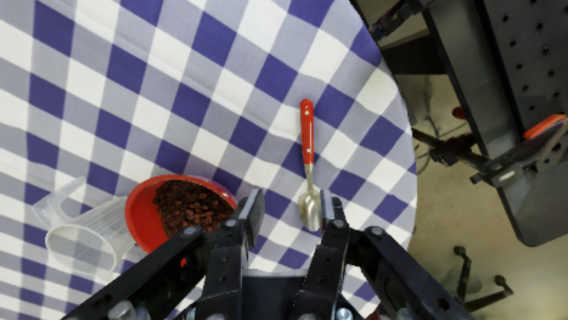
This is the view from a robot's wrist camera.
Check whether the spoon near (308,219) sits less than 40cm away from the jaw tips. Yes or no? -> yes
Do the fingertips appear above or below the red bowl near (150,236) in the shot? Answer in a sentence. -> The fingertips appear above the red bowl near (150,236) in the shot.
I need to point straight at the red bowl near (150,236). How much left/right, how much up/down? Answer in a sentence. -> In the plane perpendicular to the gripper's axis, the tool must move to align with the red bowl near (150,236) by 22.2cm to the left and 13.4cm down.
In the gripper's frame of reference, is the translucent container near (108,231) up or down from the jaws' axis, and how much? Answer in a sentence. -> To line the gripper up with the translucent container in its own frame, it must move 9.9cm down.
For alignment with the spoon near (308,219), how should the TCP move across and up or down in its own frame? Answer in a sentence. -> The alignment correction needed for the spoon near (308,219) in the gripper frame is 0.9cm to the right and 12.2cm down.
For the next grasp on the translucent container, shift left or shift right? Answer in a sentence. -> To center on the translucent container, the arm must translate left.
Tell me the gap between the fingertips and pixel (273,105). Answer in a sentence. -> Right now, pixel (273,105) is 16.9cm from the gripper tips.
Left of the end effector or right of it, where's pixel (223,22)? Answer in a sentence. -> To line up with pixel (223,22), the gripper must shift left.
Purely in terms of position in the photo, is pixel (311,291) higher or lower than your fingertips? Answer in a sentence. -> In the photo, pixel (311,291) appears lower than the fingertips.
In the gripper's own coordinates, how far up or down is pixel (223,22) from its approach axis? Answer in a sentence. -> For the arm to point straight at pixel (223,22), its up/down shift in the gripper's own frame is 13.7cm up.
